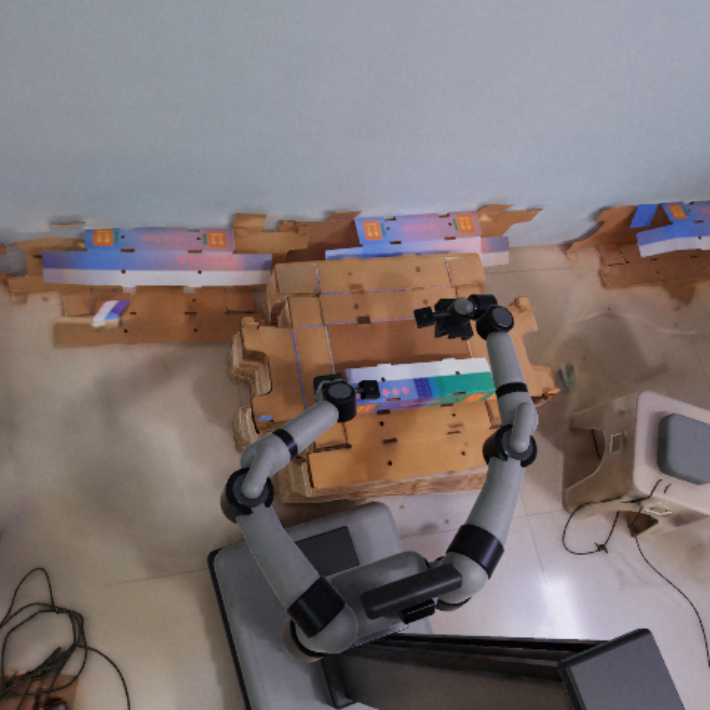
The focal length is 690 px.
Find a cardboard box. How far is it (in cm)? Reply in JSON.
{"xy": [130, 258], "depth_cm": 180.5}
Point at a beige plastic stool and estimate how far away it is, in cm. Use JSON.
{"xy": [636, 440], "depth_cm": 185.3}
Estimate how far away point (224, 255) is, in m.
1.856
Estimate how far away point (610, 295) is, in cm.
239.4
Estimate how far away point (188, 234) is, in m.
1.866
